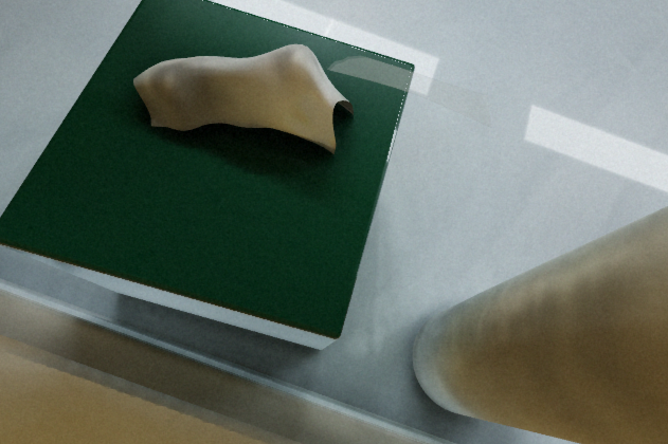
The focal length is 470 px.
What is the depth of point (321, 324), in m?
0.150
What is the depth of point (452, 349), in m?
0.190
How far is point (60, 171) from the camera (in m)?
0.157
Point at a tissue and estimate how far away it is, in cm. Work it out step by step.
Position in the image: (274, 77)
Endpoints: (143, 72), (351, 104)
Span in the image = √((351 - 143)² + (104 - 72)²) = 210 px
Real span ≈ 7.3 cm
Distance from the camera = focal length × real span / span in the image = 470 × 7.3 / 210 = 16.3 cm
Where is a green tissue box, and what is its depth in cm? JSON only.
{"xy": [186, 247], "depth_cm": 15.3}
